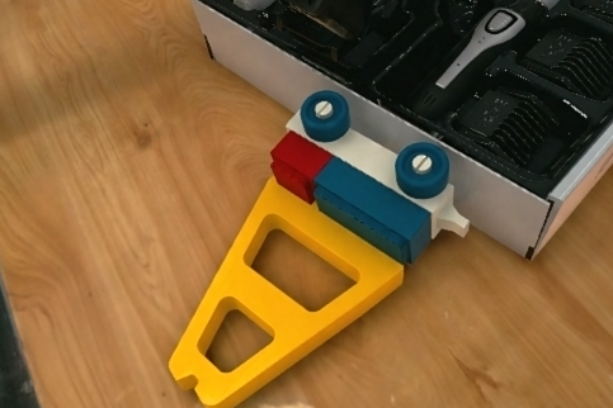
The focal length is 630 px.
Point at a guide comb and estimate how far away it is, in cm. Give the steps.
Location: (482, 118)
Opposite edges: (479, 99), (532, 146)
Apparent size = √((532 - 479)² + (146 - 99)²) = 71 px
Physical size ≈ 4.0 cm
Distance from the camera = focal length · physical size / apparent size = 630 · 4.0 / 71 = 35.5 cm
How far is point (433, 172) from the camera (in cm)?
31.5
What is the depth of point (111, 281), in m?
0.372
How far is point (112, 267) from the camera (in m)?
0.377
